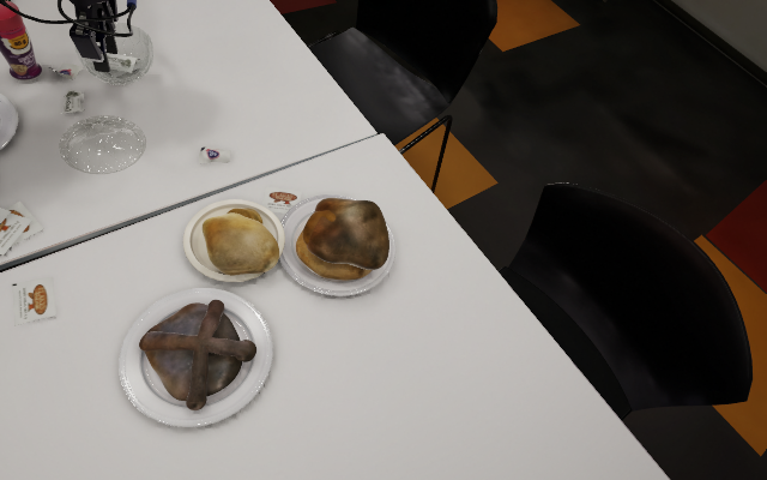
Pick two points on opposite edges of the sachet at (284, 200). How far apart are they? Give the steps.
Actual size ≈ 5.8 cm
Edges: (263, 198), (299, 202)
Apparent size = √((299 − 263)² + (202 − 198)²) = 36 px
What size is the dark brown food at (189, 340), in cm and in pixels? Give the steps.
Actual size ≈ 12.2 cm
Edges: (170, 315), (226, 386)
Apparent size = √((226 − 170)² + (386 − 315)²) = 90 px
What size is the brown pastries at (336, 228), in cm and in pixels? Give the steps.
Actual size ≈ 12.4 cm
Edges: (305, 223), (389, 239)
Apparent size = √((389 − 305)² + (239 − 223)²) = 86 px
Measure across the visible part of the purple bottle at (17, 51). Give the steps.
Actual size ≈ 8.9 cm
Edges: (10, 31), (28, 80)
Apparent size = √((28 − 10)² + (80 − 31)²) = 52 px
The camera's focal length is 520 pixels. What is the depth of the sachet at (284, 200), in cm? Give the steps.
Distance from the camera = focal length × actual size ÷ apparent size = 520 × 5.8 ÷ 36 = 83.8 cm
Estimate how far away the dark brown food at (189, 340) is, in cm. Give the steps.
Distance from the camera = focal length × actual size ÷ apparent size = 520 × 12.2 ÷ 90 = 70.5 cm
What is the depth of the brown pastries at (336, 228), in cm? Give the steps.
Distance from the camera = focal length × actual size ÷ apparent size = 520 × 12.4 ÷ 86 = 75.0 cm
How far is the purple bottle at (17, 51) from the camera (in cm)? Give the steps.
Distance from the camera = focal length × actual size ÷ apparent size = 520 × 8.9 ÷ 52 = 89.0 cm
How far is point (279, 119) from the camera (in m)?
0.961
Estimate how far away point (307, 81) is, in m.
1.034
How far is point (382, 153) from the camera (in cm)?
96.8
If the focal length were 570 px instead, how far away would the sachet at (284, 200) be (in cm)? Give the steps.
Distance from the camera = focal length × actual size ÷ apparent size = 570 × 5.8 ÷ 36 = 91.8 cm
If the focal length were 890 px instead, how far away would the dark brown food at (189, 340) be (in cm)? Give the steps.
Distance from the camera = focal length × actual size ÷ apparent size = 890 × 12.2 ÷ 90 = 120.6 cm
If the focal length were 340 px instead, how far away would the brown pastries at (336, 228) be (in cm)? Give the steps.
Distance from the camera = focal length × actual size ÷ apparent size = 340 × 12.4 ÷ 86 = 49.0 cm
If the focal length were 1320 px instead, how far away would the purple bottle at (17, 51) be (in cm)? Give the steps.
Distance from the camera = focal length × actual size ÷ apparent size = 1320 × 8.9 ÷ 52 = 225.9 cm
